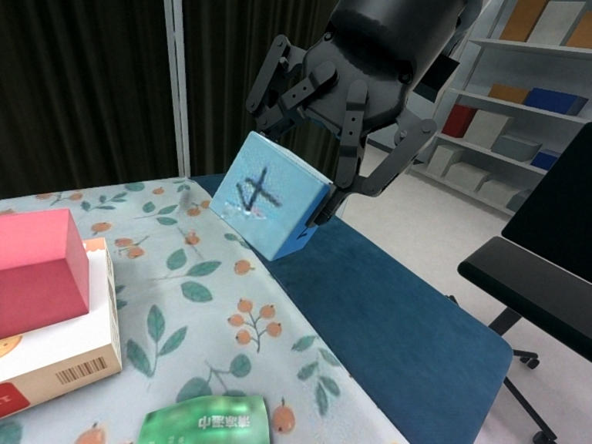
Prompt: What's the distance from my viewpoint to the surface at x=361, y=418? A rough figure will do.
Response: 9 inches

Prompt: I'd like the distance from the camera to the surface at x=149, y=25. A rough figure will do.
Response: 22 inches

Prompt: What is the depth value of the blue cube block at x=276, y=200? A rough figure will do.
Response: 7 inches

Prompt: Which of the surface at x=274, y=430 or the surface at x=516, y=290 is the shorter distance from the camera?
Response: the surface at x=274, y=430

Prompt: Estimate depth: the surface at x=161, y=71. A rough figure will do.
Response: 25 inches

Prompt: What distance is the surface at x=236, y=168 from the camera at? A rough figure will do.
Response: 7 inches

